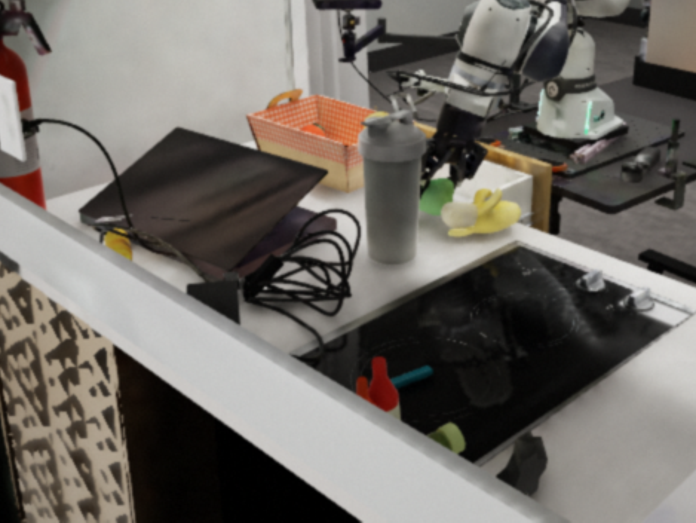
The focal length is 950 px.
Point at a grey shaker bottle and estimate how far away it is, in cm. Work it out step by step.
Pixel: (391, 214)
Endpoints: (365, 210), (418, 210)
Apparent span = 418 - 365 = 53 px
True span ≈ 7.8 cm
Depth = focal length · true span / apparent span = 950 · 7.8 / 53 = 139.8 cm
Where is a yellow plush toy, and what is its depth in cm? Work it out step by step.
Pixel: (462, 216)
Endpoints: (449, 226), (509, 202)
Apparent span = √((509 - 449)² + (226 - 202)²) = 65 px
True span ≈ 10.5 cm
Depth = focal length · true span / apparent span = 950 · 10.5 / 65 = 153.5 cm
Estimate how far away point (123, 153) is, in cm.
179.6
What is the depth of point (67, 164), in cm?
171.6
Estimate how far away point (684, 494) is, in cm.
94.6
